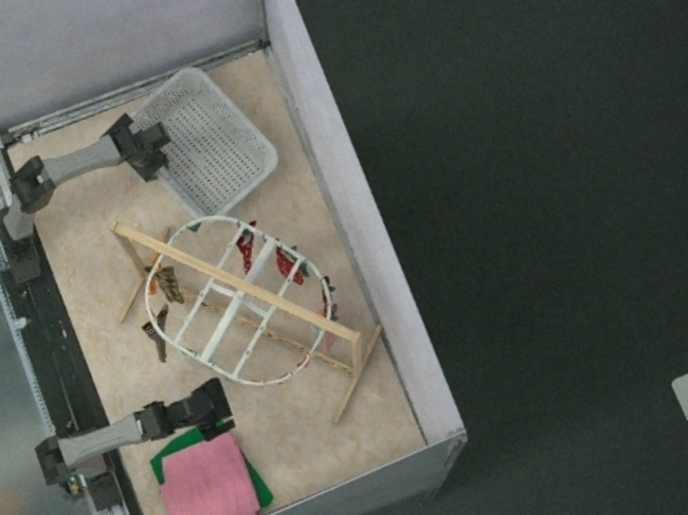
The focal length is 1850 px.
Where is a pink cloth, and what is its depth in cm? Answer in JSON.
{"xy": [202, 495], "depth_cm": 452.2}
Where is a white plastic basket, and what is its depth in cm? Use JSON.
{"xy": [196, 209], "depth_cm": 462.0}
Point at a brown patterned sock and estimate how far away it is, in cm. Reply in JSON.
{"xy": [169, 285], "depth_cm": 430.8}
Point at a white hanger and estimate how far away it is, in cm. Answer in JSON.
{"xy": [239, 298], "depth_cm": 412.1}
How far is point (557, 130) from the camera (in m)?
5.442
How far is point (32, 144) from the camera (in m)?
4.744
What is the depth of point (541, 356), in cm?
531.9
